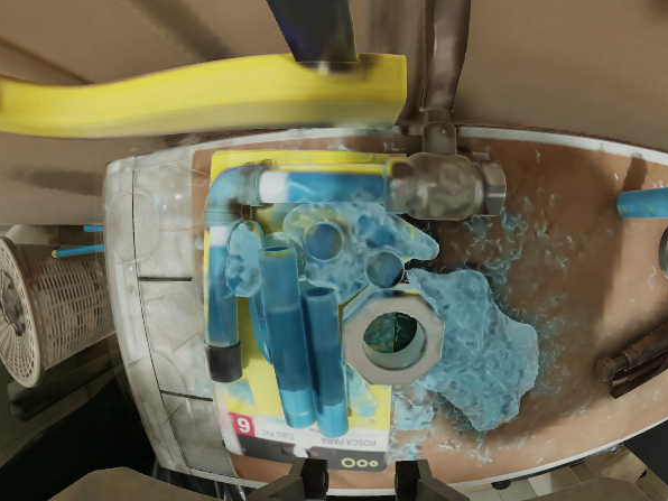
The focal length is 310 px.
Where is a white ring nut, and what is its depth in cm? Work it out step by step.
Pixel: (380, 300)
Endpoints: (342, 334), (443, 334)
Size in the image = 443 − 342 = 101 px
Physical size ≈ 5.6 cm
Depth = focal length × physical size ÷ size in the image = 310 × 5.6 ÷ 101 = 17.2 cm
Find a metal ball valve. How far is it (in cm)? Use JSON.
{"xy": [458, 186], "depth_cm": 15.1}
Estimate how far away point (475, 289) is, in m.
0.185
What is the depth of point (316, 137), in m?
0.185
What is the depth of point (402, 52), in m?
0.178
